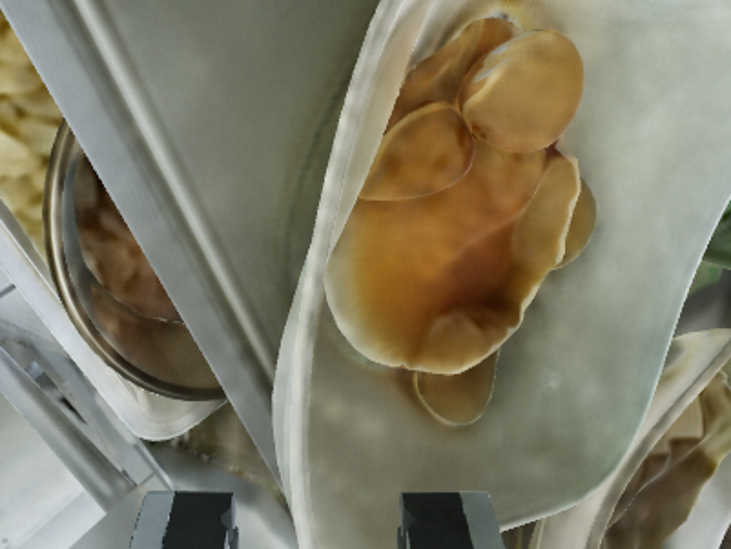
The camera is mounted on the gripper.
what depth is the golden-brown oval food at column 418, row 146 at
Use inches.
Roughly 6.1 in.
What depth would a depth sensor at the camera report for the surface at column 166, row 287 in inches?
Roughly 6.9 in.
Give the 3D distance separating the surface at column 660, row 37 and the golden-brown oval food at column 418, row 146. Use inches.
Roughly 3.3 in.
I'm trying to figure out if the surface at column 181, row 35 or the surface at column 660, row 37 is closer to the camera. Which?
The surface at column 181, row 35.
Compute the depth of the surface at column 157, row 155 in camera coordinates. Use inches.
Roughly 5.1 in.
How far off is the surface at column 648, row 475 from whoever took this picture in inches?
Roughly 11.3 in.
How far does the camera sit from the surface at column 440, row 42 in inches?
Roughly 6.4 in.
